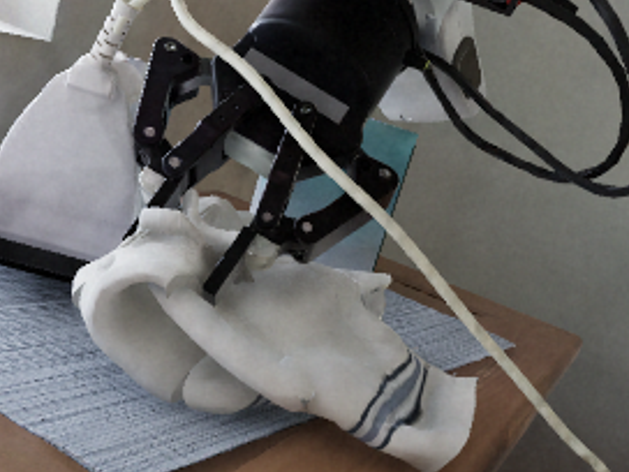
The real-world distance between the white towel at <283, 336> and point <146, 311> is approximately 7cm.
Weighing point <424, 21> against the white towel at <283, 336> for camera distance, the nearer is the white towel at <283, 336>.
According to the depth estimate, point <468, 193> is 112cm from the camera.
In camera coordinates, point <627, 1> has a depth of 104cm.
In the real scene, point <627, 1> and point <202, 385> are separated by 84cm, point to point.
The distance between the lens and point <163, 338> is 40cm.
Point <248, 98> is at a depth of 42cm.
